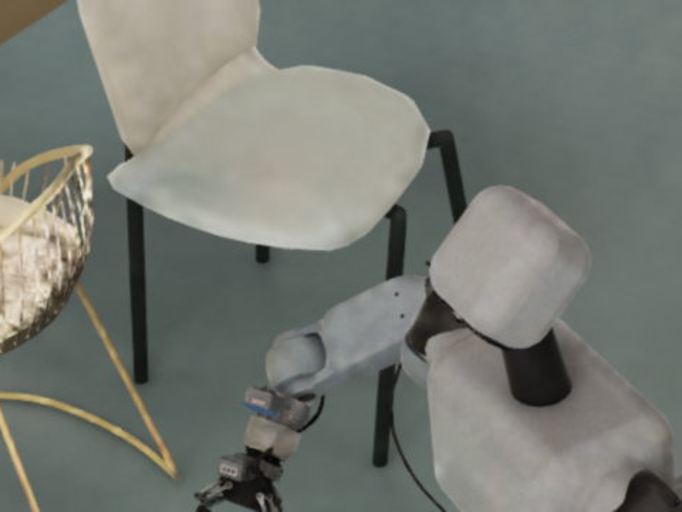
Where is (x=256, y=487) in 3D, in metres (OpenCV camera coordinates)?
(-0.119, 0.325, 4.288)

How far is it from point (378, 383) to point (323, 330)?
41.6 cm

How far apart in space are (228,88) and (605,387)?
4.401ft

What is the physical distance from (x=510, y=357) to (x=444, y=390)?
0.144 m

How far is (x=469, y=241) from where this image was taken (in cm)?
348.9

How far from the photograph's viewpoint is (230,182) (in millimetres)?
4593

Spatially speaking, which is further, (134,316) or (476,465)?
(134,316)

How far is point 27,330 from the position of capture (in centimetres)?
439.3

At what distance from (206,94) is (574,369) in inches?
50.96

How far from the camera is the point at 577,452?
3.560 metres

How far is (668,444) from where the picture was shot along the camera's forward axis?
11.819 ft

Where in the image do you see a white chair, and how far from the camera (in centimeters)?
(220, 160), 463.8 centimeters

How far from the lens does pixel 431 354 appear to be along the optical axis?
12.447 feet

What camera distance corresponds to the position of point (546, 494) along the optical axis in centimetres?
355.2

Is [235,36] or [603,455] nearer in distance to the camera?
[603,455]

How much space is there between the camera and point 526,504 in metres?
3.588

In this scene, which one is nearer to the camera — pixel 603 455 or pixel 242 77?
pixel 603 455

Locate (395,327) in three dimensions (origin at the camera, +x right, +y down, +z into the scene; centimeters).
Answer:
(7.5, 9.9, 420.7)
